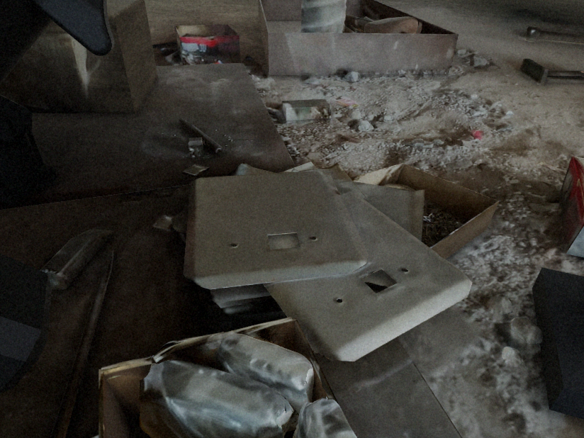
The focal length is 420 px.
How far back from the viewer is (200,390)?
22.0cm

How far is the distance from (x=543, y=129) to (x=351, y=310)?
68.8 centimetres

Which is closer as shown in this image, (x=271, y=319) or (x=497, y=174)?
(x=271, y=319)

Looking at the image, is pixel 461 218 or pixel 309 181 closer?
pixel 309 181

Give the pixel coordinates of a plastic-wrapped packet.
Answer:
(249, 416)

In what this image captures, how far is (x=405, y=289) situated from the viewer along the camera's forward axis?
1.010 feet

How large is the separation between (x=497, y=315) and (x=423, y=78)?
31.72 inches

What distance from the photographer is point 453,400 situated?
31.3 centimetres

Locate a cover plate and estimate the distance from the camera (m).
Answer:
[297, 205], 0.394 m

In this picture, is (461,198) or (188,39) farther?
(188,39)

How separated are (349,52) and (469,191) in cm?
62.5

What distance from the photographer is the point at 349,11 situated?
160.0cm

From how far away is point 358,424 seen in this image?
0.260 metres

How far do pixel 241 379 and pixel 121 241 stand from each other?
0.795ft

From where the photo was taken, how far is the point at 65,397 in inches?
10.49

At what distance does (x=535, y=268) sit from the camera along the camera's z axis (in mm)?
445

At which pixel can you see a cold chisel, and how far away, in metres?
(83,244), 0.385 metres

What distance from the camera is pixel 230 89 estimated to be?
2.652 feet

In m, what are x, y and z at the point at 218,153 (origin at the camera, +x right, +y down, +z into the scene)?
(-0.098, -0.088, 0.573)

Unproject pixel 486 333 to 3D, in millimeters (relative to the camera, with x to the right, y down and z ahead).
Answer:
(173, 102, 359)
